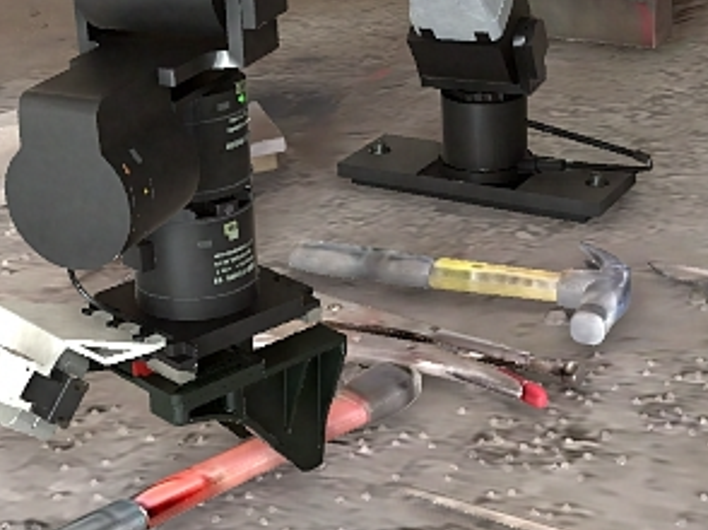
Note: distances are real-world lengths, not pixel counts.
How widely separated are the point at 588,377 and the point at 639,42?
66.1 cm

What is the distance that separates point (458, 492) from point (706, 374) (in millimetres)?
183

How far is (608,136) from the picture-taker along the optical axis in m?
1.234

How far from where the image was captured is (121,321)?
70.9 cm

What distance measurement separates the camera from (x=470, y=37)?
1.025 meters

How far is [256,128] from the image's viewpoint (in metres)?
1.193

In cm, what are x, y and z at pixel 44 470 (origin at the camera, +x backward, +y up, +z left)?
(-80.3, -10.5, 15.8)

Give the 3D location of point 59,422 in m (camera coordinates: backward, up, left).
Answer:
(-0.663, -0.066, 0.124)

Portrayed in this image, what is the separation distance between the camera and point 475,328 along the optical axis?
0.927 metres

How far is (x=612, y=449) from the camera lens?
0.791 meters

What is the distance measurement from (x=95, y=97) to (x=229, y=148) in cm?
9.4

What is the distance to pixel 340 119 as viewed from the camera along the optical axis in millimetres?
1298

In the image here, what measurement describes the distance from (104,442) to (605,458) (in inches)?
10.34

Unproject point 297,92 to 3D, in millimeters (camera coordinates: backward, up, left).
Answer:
(-1372, 152, 50)

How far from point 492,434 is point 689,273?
224 millimetres

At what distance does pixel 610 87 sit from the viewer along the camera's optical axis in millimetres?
1347

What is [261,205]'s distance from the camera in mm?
1122
